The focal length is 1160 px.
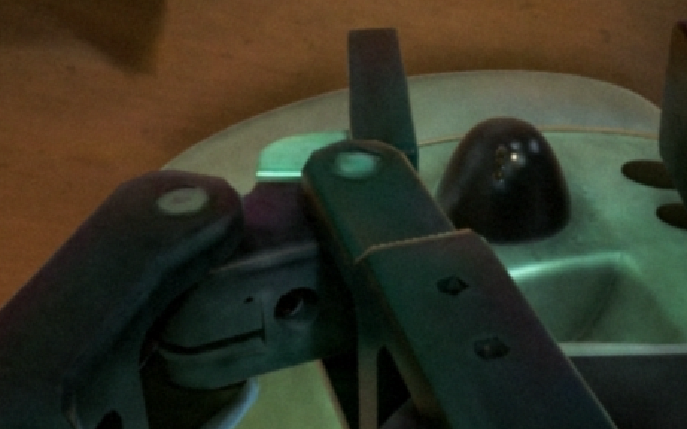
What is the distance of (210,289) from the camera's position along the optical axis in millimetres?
120

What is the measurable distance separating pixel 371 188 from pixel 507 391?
38mm

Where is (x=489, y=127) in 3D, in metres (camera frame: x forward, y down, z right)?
(0.206, -0.015, 0.026)

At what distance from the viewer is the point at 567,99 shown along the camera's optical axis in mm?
251

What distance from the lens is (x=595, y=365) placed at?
9.9 cm

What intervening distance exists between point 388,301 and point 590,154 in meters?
0.140

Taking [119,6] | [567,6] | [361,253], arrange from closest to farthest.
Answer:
[361,253] < [119,6] < [567,6]

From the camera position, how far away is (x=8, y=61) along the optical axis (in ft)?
0.786

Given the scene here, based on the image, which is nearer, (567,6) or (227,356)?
(227,356)

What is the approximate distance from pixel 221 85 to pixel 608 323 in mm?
103

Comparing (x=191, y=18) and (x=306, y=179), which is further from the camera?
(x=191, y=18)

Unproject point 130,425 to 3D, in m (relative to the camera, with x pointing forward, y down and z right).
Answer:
(0.108, 0.020, -0.020)

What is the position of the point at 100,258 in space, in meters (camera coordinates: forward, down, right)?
(0.111, 0.004, -0.023)

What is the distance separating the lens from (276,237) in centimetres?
12.3

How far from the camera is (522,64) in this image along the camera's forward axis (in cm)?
27.5

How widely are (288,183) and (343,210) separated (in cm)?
1.7

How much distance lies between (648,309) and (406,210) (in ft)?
0.304

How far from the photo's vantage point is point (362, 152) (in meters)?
0.128

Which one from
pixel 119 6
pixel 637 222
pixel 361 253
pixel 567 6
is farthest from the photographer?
pixel 567 6

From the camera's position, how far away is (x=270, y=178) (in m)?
0.135

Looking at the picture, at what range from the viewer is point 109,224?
116 millimetres

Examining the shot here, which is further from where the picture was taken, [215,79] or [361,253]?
[215,79]

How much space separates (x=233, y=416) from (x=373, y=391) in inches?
0.97
